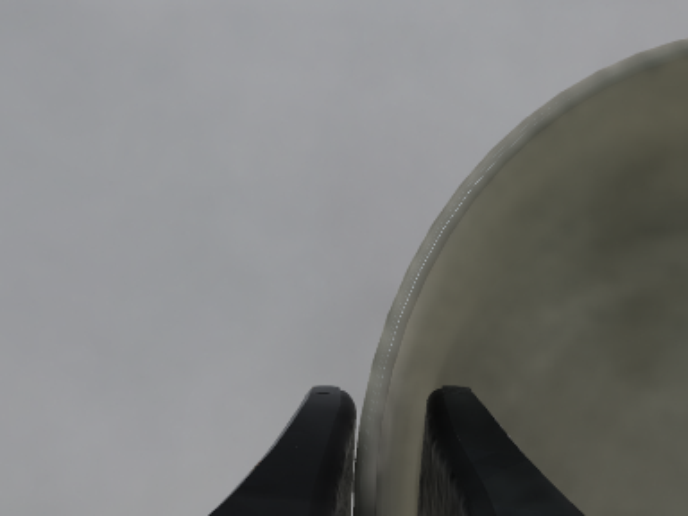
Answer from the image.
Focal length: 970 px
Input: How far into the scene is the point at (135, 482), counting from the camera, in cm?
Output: Estimated at 43.1 cm.
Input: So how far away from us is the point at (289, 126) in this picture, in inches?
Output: It's about 17.1 in away.
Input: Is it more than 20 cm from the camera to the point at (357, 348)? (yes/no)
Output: yes
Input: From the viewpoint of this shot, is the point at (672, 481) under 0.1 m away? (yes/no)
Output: no
